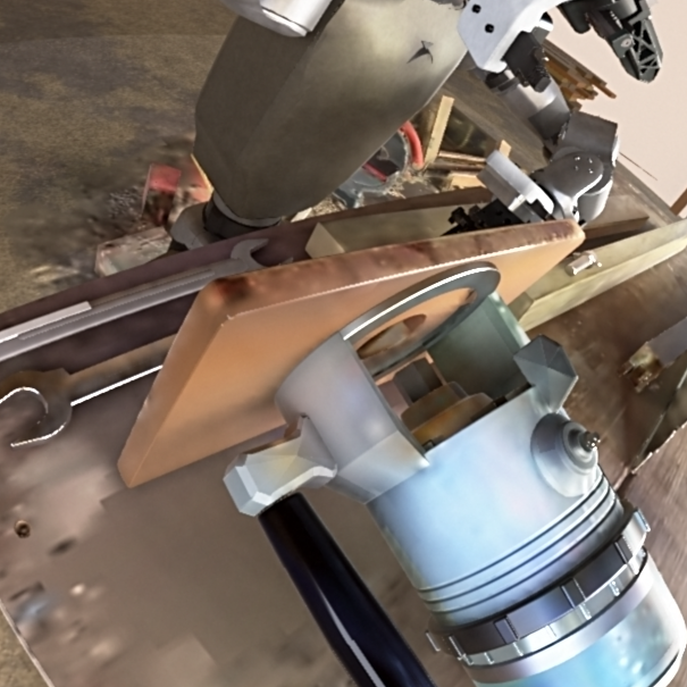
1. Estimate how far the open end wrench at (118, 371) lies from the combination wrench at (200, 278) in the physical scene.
106 mm
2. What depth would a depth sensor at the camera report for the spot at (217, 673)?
250 mm
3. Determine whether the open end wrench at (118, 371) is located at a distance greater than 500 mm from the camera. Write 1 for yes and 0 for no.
0
